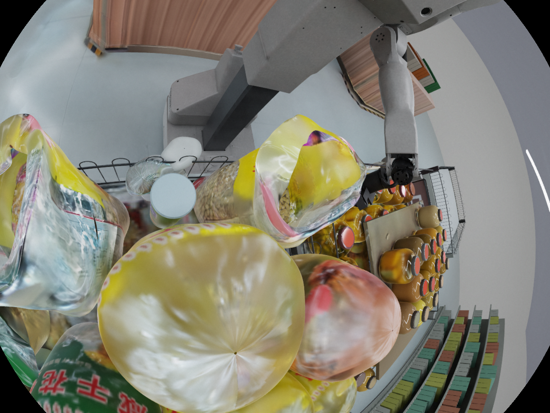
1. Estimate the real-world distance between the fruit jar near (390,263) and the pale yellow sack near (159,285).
27.1 in
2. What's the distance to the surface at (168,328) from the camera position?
5.8 in
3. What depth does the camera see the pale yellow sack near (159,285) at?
6.5 in
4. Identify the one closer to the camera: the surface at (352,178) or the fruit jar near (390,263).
the surface at (352,178)
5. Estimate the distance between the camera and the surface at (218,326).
6.4 in
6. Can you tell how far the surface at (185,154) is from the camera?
16.1 in
